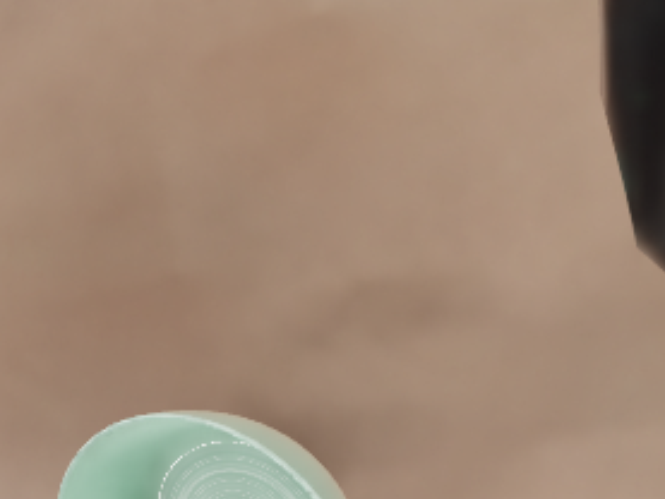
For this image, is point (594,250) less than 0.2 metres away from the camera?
No.
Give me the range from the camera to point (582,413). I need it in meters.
0.240 metres.
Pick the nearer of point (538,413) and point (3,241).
Point (538,413) is in front.
